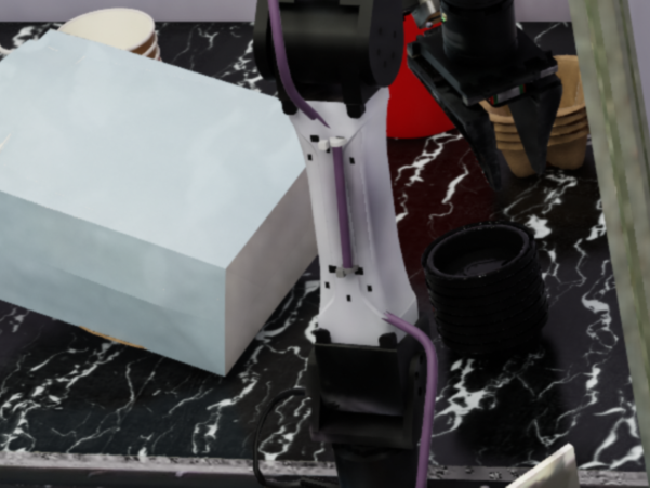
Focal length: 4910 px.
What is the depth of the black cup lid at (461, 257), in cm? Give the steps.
Actual size: about 9.0 cm
Opposite edges: (422, 267), (534, 240)
Apparent size = sqrt((534 - 422)^2 + (267 - 240)^2) = 115 px
Depth = focal length * actual size / apparent size = 4910 * 9.0 / 115 = 384.3 cm
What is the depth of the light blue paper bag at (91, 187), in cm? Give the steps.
Actual size: about 23.5 cm
Opposite edges: (40, 313), (145, 56)
Apparent size = sqrt((145 - 40)^2 + (313 - 56)^2) = 278 px
Depth = focal length * actual size / apparent size = 4910 * 23.5 / 278 = 415.1 cm
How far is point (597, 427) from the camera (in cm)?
373.8
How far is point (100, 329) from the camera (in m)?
3.915
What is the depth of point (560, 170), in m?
4.100
